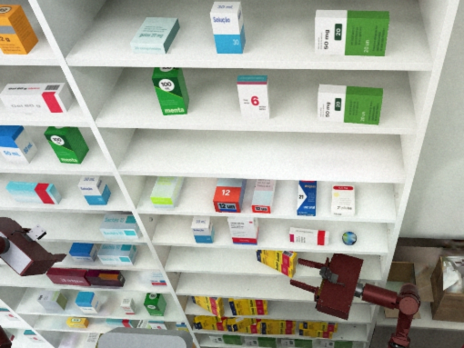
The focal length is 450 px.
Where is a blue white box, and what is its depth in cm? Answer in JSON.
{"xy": [85, 301], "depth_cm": 155.7}
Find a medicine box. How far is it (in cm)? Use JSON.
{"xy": [17, 193], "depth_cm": 111.6}
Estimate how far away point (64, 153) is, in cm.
99.7
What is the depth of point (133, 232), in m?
1.199
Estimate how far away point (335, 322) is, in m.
1.507
